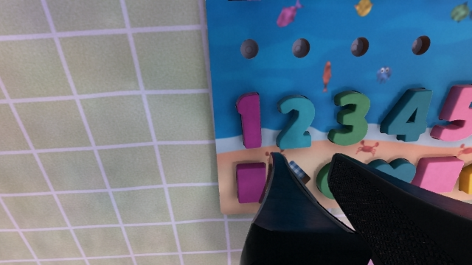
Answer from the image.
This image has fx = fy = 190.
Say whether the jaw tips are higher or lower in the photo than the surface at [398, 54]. lower
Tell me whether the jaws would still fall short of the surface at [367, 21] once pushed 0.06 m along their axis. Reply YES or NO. NO
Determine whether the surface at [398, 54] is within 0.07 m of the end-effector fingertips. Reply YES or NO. NO
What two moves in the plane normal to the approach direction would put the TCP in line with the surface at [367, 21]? 0.040 m to the right and 0.079 m up
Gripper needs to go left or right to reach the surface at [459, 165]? right
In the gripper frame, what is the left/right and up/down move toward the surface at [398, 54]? 0.064 m to the right and 0.061 m up
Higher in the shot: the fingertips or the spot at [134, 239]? the fingertips
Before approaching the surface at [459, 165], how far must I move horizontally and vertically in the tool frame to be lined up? 0.129 m to the right and 0.017 m down
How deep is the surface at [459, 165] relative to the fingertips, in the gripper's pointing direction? approximately 0.024 m
